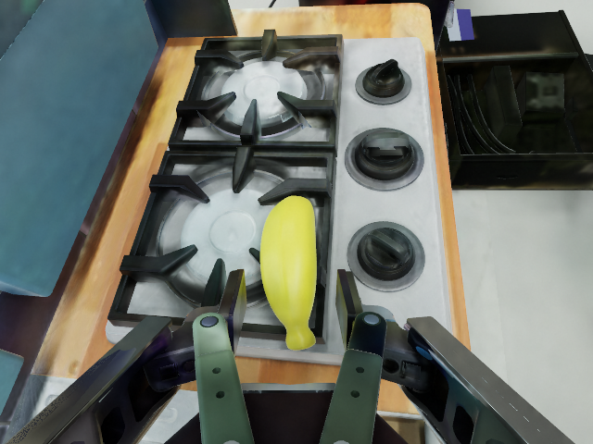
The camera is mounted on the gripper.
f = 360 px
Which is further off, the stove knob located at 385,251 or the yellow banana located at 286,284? the stove knob
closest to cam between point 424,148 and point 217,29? point 424,148
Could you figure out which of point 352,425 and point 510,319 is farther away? point 510,319
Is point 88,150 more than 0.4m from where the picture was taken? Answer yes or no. no
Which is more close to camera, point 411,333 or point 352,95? point 411,333
